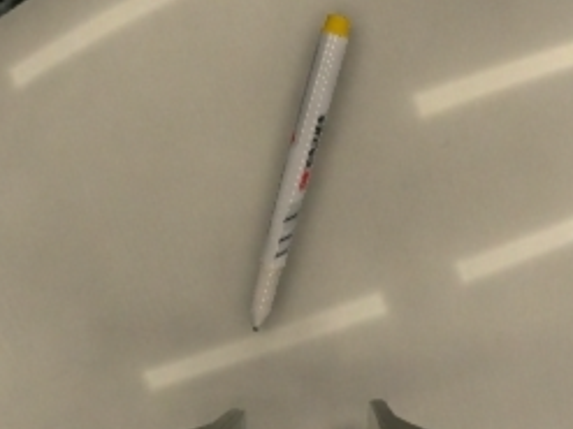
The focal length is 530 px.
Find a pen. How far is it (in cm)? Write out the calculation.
Position in the image: (267, 279)
Edge pixels: (252, 324), (339, 16)
Apparent size = √((339 - 252)² + (324 - 16)²) = 320 px
True size ≈ 12.7 cm
Depth = focal length · true size / apparent size = 530 · 12.7 / 320 = 21.0 cm
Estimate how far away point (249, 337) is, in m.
0.229
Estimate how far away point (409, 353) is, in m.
0.230
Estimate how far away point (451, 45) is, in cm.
19.1
